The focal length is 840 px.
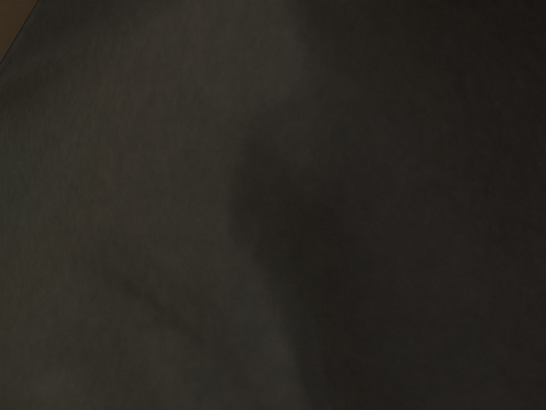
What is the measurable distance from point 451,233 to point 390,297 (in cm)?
1.7

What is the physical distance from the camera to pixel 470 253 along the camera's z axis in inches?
6.15

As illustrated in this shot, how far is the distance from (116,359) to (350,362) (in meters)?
0.052

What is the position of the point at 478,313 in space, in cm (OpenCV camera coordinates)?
(3.9, 2.0, 15.7)

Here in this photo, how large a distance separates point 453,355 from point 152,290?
6.5cm

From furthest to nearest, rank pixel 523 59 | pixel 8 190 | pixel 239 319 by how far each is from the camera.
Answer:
1. pixel 8 190
2. pixel 239 319
3. pixel 523 59

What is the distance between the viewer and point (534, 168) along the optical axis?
0.489ft

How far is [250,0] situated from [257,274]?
0.189ft

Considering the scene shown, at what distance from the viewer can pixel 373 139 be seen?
163 mm

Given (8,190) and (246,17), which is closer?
(246,17)

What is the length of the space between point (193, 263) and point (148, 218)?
0.015 metres

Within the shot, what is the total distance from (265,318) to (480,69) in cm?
6.5

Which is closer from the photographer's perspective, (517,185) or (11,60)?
(517,185)

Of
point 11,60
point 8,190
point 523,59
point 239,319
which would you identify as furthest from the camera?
point 11,60

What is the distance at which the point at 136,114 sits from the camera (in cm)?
18.7

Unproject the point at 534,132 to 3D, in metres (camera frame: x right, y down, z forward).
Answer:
(0.047, -0.013, 0.148)

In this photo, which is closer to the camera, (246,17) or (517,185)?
(517,185)

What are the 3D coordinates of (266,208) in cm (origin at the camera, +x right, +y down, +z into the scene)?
(-0.1, 0.1, 17.0)

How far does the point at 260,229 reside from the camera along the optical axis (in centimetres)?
17.1

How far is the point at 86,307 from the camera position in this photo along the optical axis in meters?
0.188

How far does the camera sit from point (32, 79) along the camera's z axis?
21.3 cm

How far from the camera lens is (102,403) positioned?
182mm

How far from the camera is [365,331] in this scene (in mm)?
164
